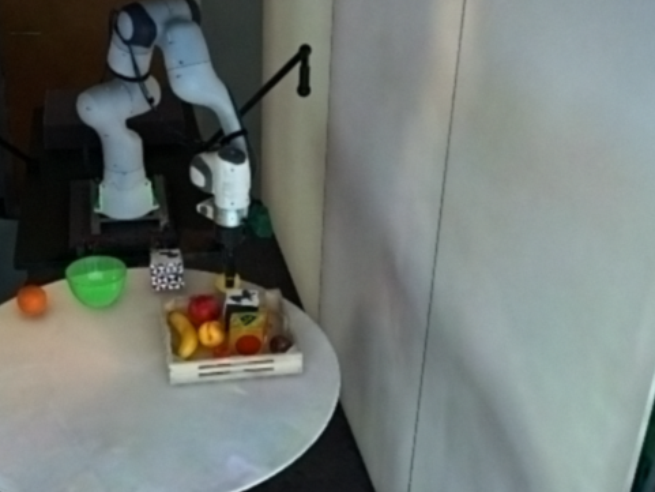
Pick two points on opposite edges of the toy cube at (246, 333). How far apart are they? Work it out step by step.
Actual span: about 8.2 cm
Opposite edges: (230, 333), (266, 333)
Apparent span = 266 - 230 = 36 px
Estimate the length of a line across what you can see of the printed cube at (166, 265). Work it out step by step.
Actual span: about 10.4 cm
Opposite edges: (165, 249), (168, 288)
Apparent span = sqrt((168 - 165)^2 + (288 - 249)^2) = 39 px
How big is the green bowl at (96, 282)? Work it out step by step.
Actual span: about 14.1 cm
Opposite edges: (67, 281), (124, 281)
Apparent span = 124 - 67 = 57 px
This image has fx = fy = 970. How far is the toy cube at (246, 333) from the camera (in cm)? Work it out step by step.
Distance from the camera = focal length * actual span / apparent span = 970 * 8.2 / 36 = 220.9 cm
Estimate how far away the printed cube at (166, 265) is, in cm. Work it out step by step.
Distance from the camera = focal length * actual span / apparent span = 970 * 10.4 / 39 = 258.7 cm
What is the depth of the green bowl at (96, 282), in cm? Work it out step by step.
Distance from the camera = focal length * actual span / apparent span = 970 * 14.1 / 57 = 239.9 cm
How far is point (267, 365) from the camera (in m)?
2.178
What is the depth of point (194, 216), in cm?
291.1
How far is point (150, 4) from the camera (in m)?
2.346
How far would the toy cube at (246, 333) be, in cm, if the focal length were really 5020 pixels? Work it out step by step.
Distance from the camera = focal length * actual span / apparent span = 5020 * 8.2 / 36 = 1143.4 cm
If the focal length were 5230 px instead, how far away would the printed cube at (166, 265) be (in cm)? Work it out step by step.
Distance from the camera = focal length * actual span / apparent span = 5230 * 10.4 / 39 = 1394.7 cm
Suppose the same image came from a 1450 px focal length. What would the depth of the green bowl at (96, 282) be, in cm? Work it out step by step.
Distance from the camera = focal length * actual span / apparent span = 1450 * 14.1 / 57 = 358.7 cm
